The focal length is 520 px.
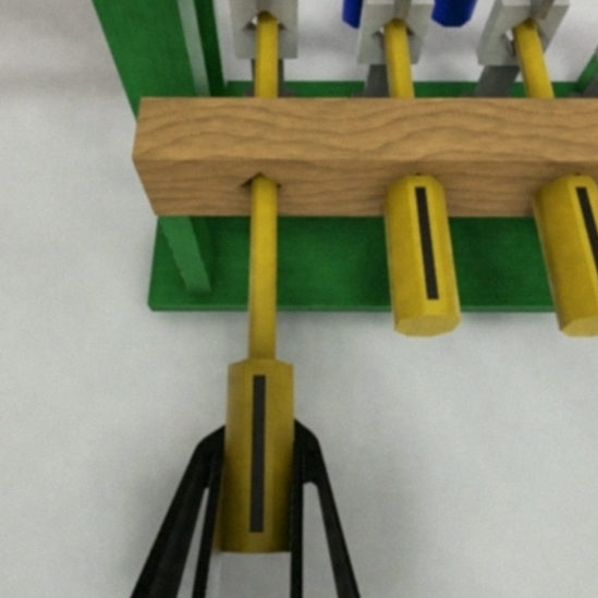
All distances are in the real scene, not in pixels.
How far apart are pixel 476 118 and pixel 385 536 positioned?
14.7cm

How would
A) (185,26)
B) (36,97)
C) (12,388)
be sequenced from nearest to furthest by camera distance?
(185,26) → (12,388) → (36,97)

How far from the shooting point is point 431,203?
0.14 metres

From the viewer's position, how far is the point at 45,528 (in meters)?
0.19

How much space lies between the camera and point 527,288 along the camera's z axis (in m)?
0.23

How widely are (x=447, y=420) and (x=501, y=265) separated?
0.241 ft

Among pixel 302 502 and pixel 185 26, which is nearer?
pixel 302 502

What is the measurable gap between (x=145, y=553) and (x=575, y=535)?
16.0 centimetres

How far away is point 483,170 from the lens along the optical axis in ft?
0.48

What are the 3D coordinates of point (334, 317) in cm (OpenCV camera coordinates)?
(1.6, 0.8, 23.0)

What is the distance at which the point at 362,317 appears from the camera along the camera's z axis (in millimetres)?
230

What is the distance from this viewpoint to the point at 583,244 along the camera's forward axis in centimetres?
13.9

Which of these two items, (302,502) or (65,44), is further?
(65,44)

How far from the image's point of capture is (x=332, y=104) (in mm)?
149

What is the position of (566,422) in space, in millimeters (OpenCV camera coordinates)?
(108, 50, 213)

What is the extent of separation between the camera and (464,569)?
7.45 inches

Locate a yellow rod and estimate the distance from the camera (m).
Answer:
(270,443), 0.116 m

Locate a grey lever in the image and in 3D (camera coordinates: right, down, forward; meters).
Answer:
(516, 2), at (0.070, -0.095, 0.174)

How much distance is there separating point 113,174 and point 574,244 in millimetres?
208
